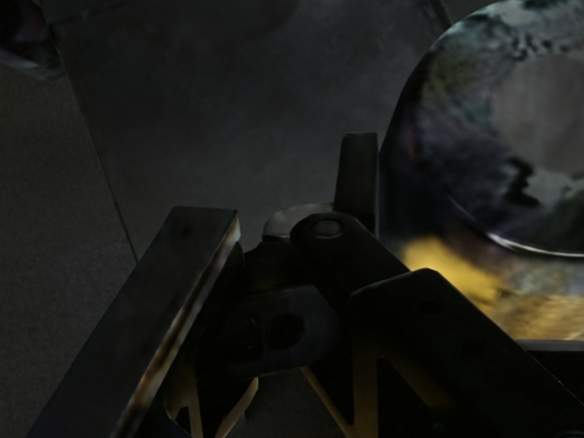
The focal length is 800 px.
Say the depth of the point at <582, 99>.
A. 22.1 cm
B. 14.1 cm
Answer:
B. 14.1 cm
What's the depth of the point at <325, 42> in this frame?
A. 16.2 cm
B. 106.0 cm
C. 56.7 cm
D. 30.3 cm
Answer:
D. 30.3 cm
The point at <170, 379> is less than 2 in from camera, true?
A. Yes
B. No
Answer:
B. No
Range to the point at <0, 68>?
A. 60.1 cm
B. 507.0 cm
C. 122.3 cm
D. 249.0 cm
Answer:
C. 122.3 cm
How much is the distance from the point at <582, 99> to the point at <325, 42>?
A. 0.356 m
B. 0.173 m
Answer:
B. 0.173 m
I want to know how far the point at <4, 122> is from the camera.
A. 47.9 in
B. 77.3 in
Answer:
A. 47.9 in
